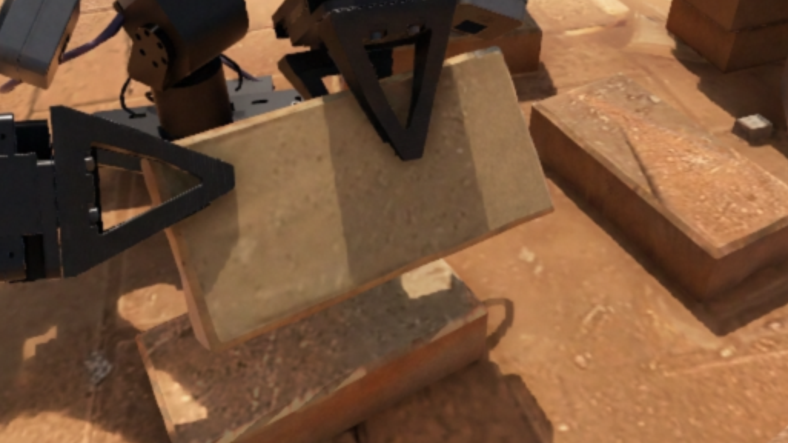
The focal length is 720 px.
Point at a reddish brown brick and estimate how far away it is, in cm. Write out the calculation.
Location: (727, 222)
Endpoints: (536, 101), (774, 265)
Apparent size = √((774 - 536)² + (265 - 101)²) = 289 px
Actual size ≈ 21.1 cm
Depth = focal length × actual size / apparent size = 720 × 21.1 / 289 = 52.6 cm
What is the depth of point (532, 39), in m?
0.704
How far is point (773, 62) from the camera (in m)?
0.718
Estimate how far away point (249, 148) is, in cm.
33.6
